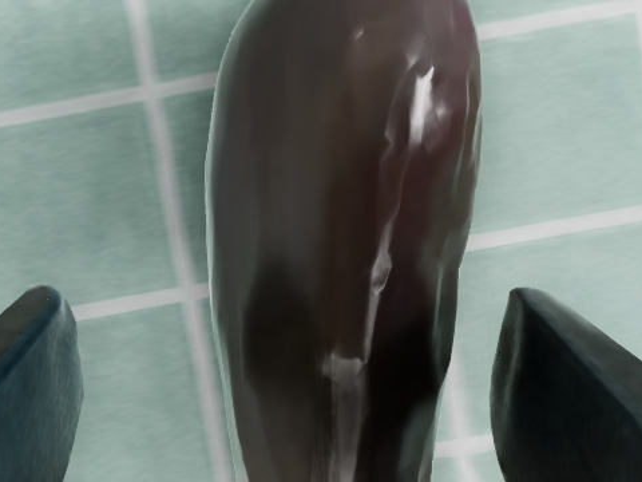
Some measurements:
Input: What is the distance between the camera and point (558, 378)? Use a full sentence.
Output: Measured from the camera, point (558, 378) is 98 millimetres away.
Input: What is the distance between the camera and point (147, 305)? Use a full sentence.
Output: Measured from the camera, point (147, 305) is 150 millimetres away.
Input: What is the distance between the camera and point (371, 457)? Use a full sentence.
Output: Measured from the camera, point (371, 457) is 113 millimetres away.
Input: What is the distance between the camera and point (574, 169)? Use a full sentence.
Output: Measured from the camera, point (574, 169) is 150 millimetres away.
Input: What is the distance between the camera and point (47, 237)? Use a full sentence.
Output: Measured from the camera, point (47, 237) is 148 millimetres away.
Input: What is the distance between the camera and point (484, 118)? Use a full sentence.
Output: Measured from the camera, point (484, 118) is 149 millimetres away.
